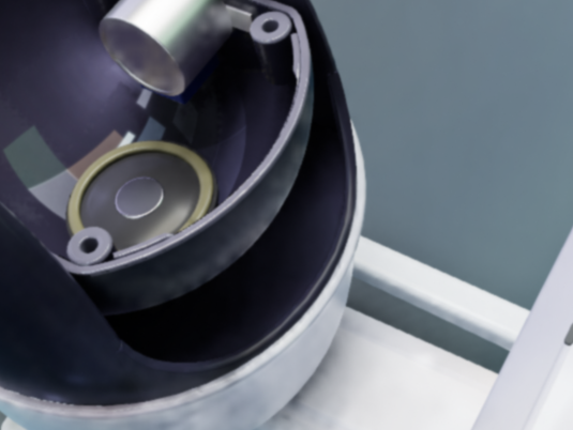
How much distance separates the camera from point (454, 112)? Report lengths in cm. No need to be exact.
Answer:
Maybe 45 cm.
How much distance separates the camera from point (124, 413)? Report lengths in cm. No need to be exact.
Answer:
Maybe 28 cm.
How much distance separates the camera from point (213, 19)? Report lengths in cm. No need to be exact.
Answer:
Maybe 29 cm.
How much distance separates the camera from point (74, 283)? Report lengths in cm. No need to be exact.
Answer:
Maybe 25 cm.
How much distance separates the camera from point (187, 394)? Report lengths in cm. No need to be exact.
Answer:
Maybe 28 cm.
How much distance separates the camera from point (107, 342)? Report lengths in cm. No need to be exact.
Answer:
Maybe 26 cm.
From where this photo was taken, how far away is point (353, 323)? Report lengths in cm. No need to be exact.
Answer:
35 cm from the camera.
